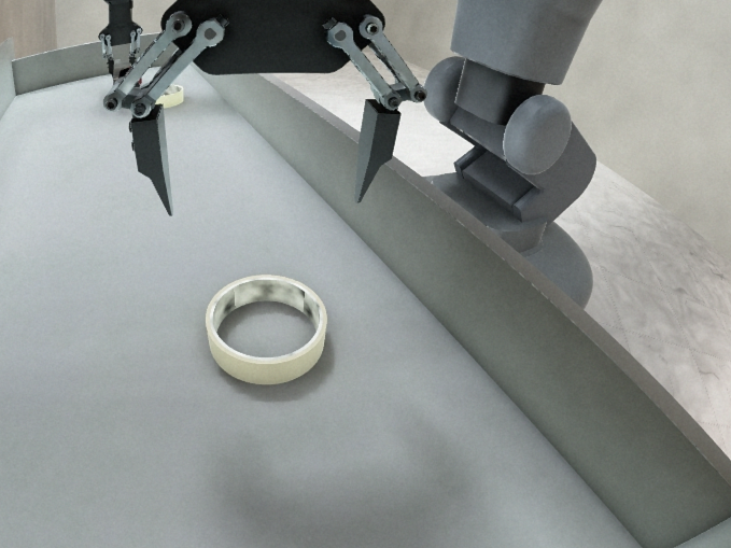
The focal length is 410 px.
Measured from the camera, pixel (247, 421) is 24 centimetres away.
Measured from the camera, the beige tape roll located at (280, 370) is 26 centimetres away.
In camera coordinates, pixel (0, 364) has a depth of 22 centimetres.
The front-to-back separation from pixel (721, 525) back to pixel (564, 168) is 62 centimetres.
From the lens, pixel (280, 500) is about 20 centimetres away.
